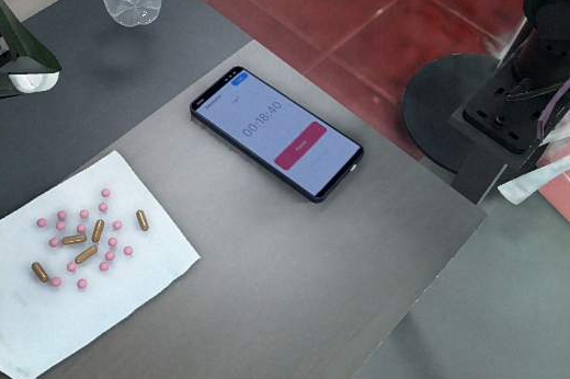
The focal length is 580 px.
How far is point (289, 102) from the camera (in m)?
0.575
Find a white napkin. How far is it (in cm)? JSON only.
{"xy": [13, 319], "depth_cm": 46.2}
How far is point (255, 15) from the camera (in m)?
1.708
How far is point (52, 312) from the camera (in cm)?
46.5
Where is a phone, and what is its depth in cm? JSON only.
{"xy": [257, 102], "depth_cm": 57.4}
